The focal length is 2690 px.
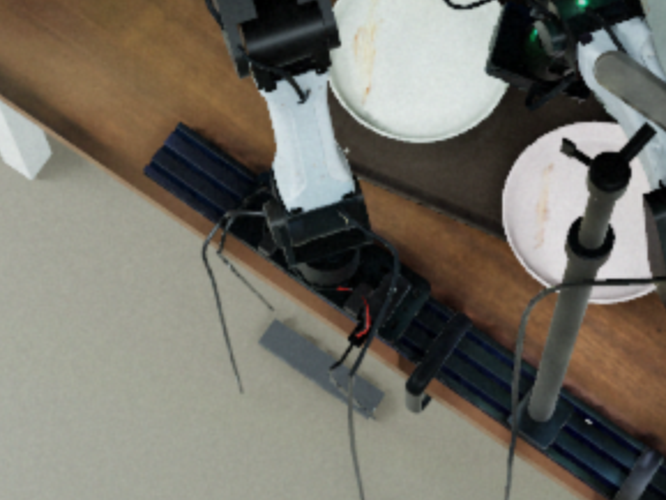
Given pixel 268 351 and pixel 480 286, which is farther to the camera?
pixel 268 351

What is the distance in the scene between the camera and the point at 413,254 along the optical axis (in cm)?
259.1

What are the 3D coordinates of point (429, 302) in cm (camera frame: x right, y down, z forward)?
(9.2, 5.0, 255.9)

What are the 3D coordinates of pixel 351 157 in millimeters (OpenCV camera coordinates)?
(18, -89, 2613)

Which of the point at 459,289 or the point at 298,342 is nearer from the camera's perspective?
the point at 459,289

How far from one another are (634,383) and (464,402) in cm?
16.3

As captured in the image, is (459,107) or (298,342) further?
(298,342)

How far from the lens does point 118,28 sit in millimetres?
2656

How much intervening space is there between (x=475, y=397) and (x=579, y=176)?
24.2cm

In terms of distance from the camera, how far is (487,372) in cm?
254.6

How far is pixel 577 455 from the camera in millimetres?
2519

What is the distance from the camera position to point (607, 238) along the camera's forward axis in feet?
6.071

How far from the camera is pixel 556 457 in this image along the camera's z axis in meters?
2.518

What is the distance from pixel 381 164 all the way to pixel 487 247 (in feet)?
0.430

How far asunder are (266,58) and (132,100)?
44.2 cm

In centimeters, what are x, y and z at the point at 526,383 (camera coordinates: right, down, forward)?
(18.2, 12.6, 253.7)

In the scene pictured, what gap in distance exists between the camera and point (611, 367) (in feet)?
8.396

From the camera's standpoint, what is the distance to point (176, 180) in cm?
260.0

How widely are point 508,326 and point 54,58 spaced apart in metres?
0.519

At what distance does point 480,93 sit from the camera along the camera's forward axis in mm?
2604

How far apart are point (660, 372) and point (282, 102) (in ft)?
1.679
